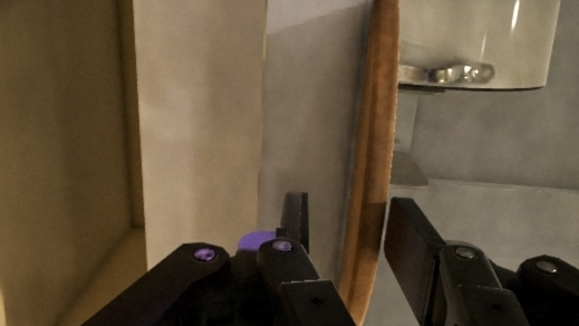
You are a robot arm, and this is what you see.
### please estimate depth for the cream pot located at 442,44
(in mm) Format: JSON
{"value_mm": 526}

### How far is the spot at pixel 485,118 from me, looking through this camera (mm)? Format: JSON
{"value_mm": 852}

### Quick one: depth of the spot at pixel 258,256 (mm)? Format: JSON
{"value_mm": 123}

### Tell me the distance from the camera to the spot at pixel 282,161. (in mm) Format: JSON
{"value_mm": 197}

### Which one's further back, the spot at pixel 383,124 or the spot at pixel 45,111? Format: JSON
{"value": "spot at pixel 45,111"}

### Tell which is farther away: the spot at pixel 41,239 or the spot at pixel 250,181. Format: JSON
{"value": "spot at pixel 41,239"}

